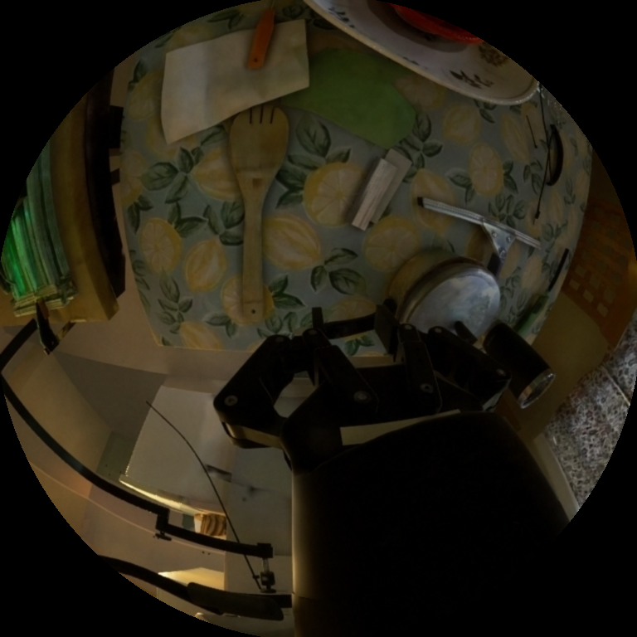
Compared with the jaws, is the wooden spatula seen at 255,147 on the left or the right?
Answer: Left
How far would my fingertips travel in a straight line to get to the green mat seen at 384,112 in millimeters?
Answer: 237 mm
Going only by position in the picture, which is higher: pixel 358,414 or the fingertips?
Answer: The fingertips
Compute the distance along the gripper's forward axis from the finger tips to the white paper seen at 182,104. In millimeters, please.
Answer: 80 mm
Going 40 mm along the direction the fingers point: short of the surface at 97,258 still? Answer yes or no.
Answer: Yes
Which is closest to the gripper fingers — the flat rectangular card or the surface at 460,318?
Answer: The surface at 460,318
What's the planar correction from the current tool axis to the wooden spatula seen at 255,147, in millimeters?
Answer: Left 86 mm, up 160 mm
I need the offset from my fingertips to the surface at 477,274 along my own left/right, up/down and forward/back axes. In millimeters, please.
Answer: Right 157 mm, up 30 mm, forward 41 mm
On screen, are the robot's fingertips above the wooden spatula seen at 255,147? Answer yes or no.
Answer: No
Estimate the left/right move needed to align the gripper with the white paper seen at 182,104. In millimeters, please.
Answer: Left 175 mm
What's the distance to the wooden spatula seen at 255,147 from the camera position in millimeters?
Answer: 185 mm
